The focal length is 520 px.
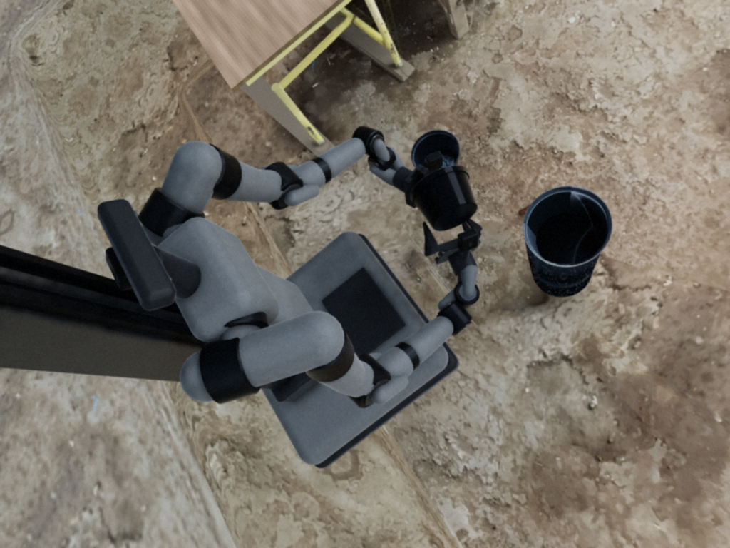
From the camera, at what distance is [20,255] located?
2.071 ft

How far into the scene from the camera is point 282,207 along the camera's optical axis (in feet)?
3.760

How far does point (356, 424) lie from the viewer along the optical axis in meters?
1.315

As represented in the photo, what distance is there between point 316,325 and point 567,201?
1.800 ft

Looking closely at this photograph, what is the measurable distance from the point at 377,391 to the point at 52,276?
57.0 cm

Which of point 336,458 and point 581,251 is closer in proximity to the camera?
point 581,251

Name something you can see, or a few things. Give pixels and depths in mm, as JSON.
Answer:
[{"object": "black plastic pot", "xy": [448, 197], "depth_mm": 1135}]

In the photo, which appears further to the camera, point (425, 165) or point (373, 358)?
point (425, 165)

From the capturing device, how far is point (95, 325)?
2.266ft

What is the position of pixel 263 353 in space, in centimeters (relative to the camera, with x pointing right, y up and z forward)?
(-14.7, -11.5, 75.3)

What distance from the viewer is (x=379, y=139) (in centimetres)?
126.1

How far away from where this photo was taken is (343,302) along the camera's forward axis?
1.390 meters

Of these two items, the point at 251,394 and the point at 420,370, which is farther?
the point at 420,370

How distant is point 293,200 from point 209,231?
0.307 m

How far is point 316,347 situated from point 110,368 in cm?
31.9

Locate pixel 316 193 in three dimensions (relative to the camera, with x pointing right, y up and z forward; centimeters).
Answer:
(-10.9, 18.2, 117.7)

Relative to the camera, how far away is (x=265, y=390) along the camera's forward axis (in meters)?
1.414

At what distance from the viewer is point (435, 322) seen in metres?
1.135
